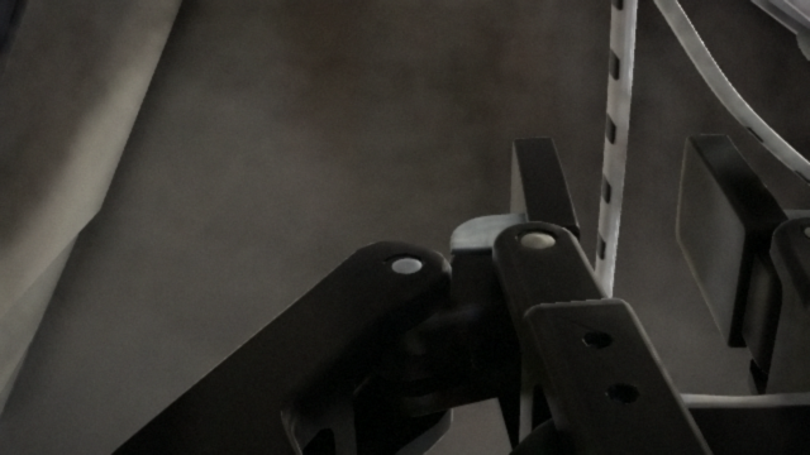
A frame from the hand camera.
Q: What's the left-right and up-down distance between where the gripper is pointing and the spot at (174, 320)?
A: Left by 0.093 metres / down by 0.046 metres
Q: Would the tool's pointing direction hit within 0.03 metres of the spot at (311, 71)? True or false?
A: False
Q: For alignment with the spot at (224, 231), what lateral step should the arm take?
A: Left by 0.080 metres
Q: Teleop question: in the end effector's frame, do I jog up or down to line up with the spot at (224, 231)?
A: Down
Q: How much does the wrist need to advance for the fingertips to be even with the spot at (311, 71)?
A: ~0.029 metres
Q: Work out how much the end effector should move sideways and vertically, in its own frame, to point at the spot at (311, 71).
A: Left by 0.059 metres / up by 0.012 metres
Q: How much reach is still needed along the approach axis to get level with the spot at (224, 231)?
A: ~0.024 metres
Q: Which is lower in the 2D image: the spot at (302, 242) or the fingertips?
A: The spot at (302, 242)
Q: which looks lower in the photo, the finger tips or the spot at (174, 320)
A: The spot at (174, 320)
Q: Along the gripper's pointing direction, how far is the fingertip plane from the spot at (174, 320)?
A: ~0.020 metres
